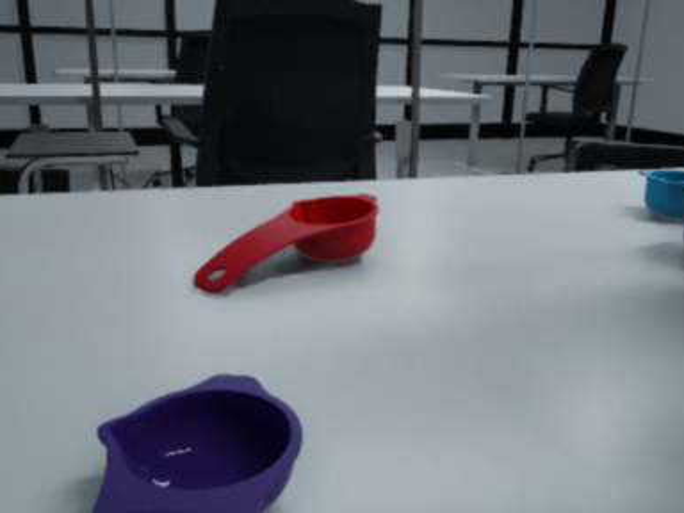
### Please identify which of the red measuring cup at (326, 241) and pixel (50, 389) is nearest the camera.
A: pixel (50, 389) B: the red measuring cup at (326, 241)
A

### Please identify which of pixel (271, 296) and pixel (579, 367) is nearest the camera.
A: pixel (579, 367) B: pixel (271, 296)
A

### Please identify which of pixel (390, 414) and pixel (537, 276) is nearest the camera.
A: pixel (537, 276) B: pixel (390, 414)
B

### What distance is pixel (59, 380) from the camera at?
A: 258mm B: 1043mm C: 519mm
A

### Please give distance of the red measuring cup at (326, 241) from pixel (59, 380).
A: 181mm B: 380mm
A

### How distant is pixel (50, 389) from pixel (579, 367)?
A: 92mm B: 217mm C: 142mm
B

